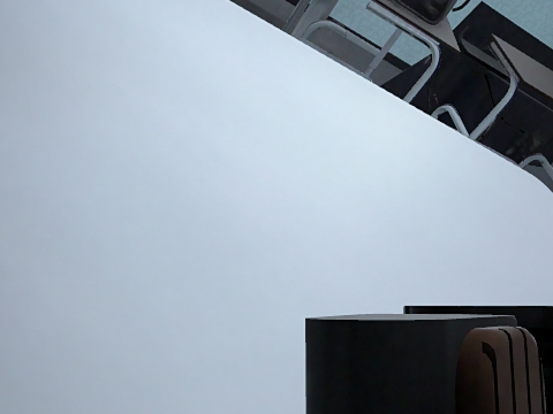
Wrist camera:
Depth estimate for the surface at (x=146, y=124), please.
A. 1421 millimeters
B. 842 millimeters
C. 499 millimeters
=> C. 499 millimeters
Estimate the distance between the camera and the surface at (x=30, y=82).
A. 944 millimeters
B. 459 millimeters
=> B. 459 millimeters
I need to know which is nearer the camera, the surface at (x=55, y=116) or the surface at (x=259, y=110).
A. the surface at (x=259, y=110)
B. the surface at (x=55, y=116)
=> B. the surface at (x=55, y=116)
